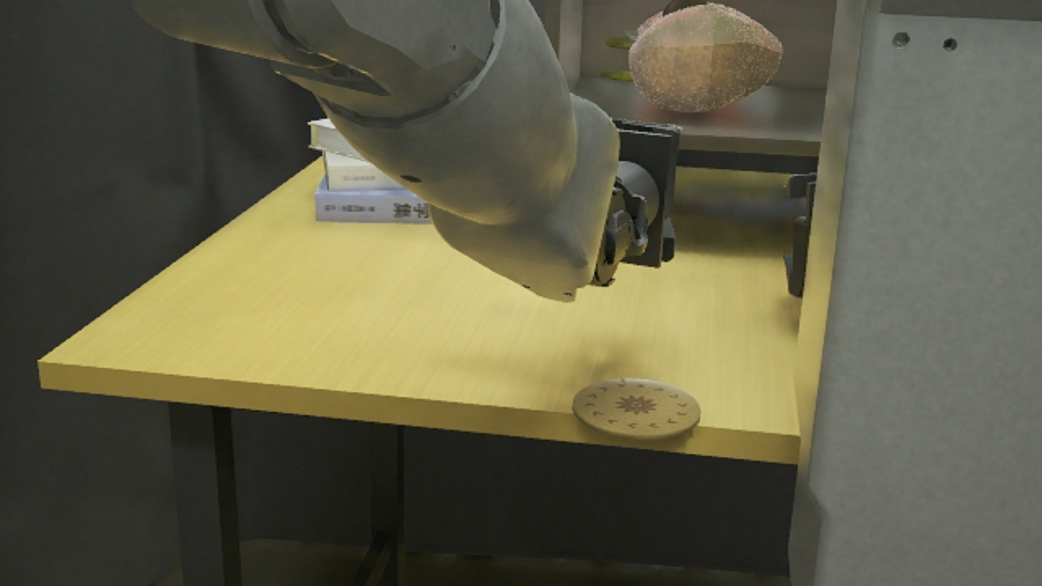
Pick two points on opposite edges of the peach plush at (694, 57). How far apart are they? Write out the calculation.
Actual span ~ 15.1 cm
Edges: (638, 29), (758, 89)
Span in the image = sqrt((758 - 638)**2 + (89 - 29)**2) = 134 px
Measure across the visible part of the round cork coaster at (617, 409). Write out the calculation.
Actual span ~ 9.6 cm
Edges: (573, 409), (699, 409)
Span in the image = 699 - 573 = 126 px
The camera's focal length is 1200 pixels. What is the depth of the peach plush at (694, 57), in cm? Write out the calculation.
Depth = focal length * actual span / span in the image = 1200 * 15.1 / 134 = 135.2 cm
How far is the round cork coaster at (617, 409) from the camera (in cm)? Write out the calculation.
Depth = focal length * actual span / span in the image = 1200 * 9.6 / 126 = 91.4 cm
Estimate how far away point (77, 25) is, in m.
1.58
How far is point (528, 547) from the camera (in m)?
2.07
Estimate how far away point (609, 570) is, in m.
2.05
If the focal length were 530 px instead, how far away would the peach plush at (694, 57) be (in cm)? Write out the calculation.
Depth = focal length * actual span / span in the image = 530 * 15.1 / 134 = 59.7 cm
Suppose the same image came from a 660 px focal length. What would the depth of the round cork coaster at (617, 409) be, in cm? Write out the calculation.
Depth = focal length * actual span / span in the image = 660 * 9.6 / 126 = 50.3 cm
